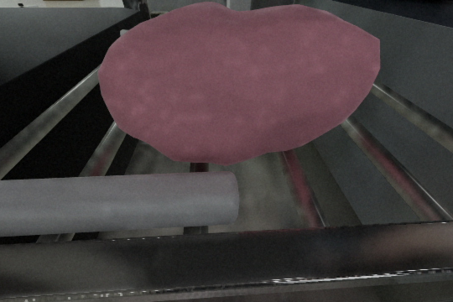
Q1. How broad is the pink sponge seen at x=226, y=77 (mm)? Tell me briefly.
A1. Around 78mm across.

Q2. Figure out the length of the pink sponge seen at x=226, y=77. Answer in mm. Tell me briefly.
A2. 122mm.

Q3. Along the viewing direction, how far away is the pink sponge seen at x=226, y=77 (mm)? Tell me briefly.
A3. Somewhere near 65mm.

